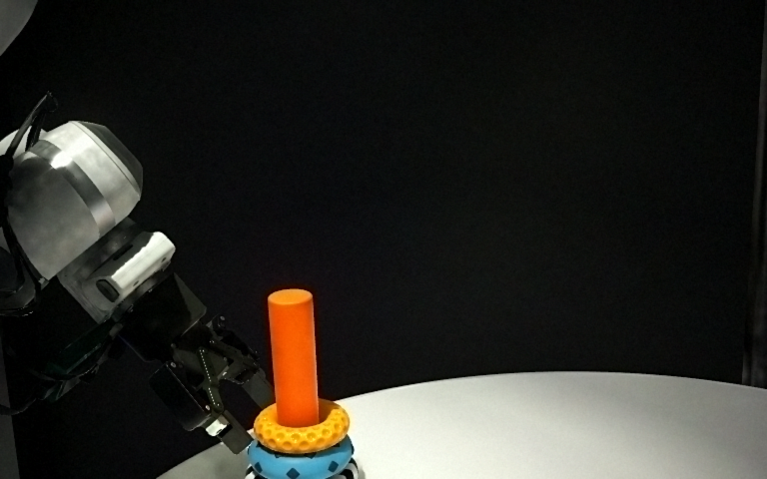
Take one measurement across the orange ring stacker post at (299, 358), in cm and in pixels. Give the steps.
Actual span ≈ 3.9 cm
Opposite edges: (272, 360), (315, 357)
Apparent span = √((315 - 272)² + (360 - 357)²) = 43 px
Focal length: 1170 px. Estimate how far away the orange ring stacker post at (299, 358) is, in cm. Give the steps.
Depth = focal length × actual span / apparent span = 1170 × 3.9 / 43 = 106.1 cm
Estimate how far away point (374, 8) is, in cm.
189.6
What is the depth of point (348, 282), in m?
2.06
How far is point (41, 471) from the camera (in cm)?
252.9
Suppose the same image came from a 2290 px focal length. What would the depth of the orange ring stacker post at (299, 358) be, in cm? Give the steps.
Depth = focal length × actual span / apparent span = 2290 × 3.9 / 43 = 207.7 cm
